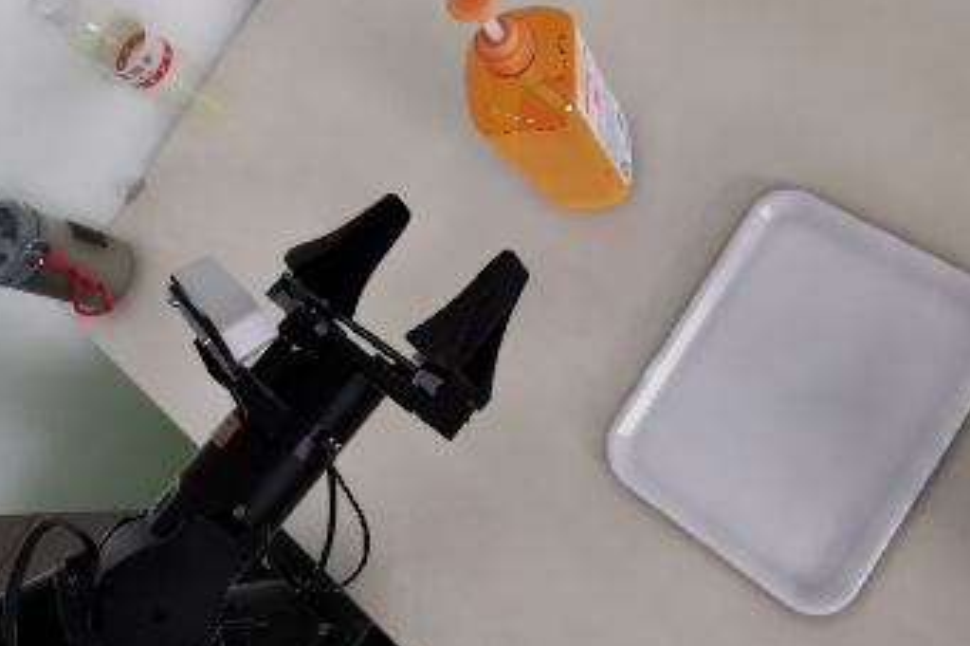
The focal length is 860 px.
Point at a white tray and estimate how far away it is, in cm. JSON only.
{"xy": [803, 314], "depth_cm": 64.4}
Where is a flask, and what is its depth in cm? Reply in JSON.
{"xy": [27, 266], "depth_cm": 77.1}
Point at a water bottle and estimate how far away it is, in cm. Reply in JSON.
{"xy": [120, 55], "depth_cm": 77.2}
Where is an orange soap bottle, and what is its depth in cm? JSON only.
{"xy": [530, 129], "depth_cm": 55.8}
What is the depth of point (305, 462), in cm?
42.3
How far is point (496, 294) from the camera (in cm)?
43.1
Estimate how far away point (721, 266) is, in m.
0.666
